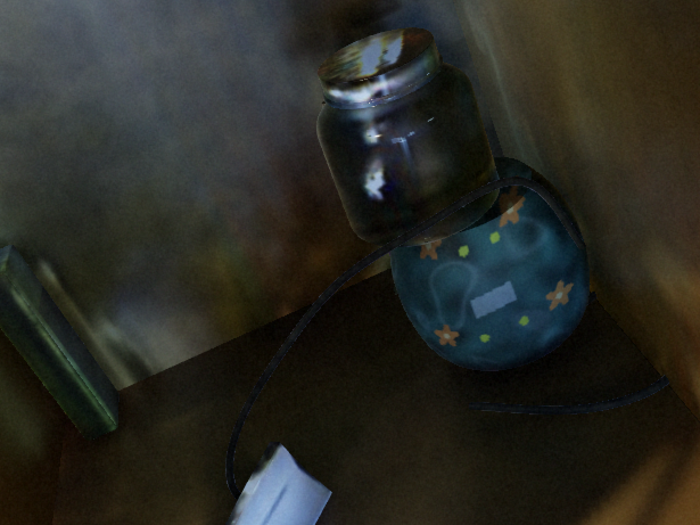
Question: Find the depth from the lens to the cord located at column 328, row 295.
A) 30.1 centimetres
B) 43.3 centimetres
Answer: B

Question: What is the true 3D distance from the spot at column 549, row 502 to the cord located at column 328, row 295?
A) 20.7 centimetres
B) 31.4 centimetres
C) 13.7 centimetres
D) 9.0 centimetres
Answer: C

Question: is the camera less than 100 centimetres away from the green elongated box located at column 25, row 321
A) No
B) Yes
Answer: B

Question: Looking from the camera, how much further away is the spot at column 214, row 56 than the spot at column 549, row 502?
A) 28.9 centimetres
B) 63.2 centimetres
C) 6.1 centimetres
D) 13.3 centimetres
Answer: D

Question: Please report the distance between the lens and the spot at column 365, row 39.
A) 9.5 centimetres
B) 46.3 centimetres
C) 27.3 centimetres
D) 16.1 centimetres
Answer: B

